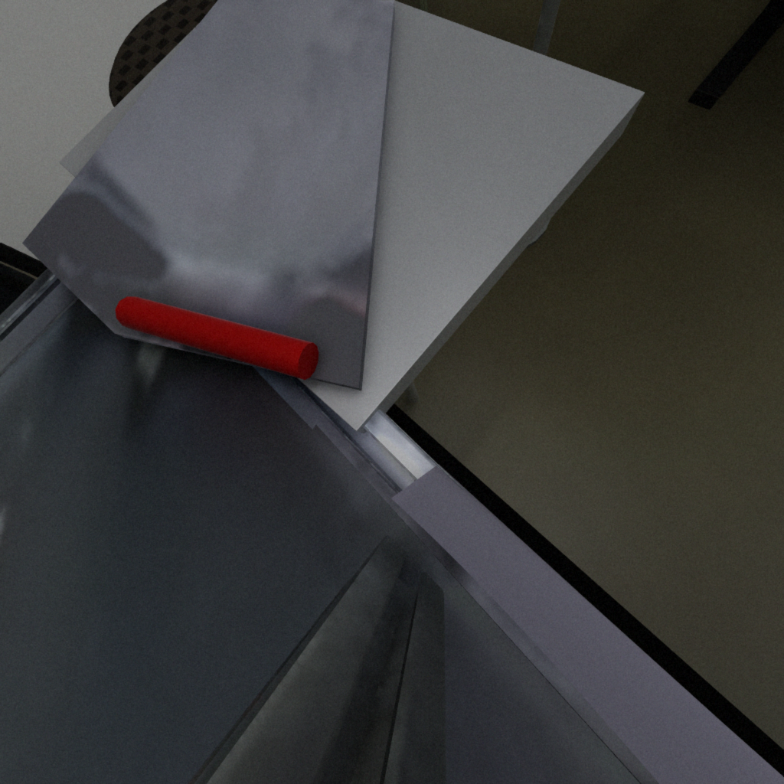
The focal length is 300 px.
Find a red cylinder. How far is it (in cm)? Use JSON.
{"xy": [272, 349], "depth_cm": 12.1}
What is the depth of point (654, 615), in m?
0.695
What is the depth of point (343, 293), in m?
0.140
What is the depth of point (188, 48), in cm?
19.9
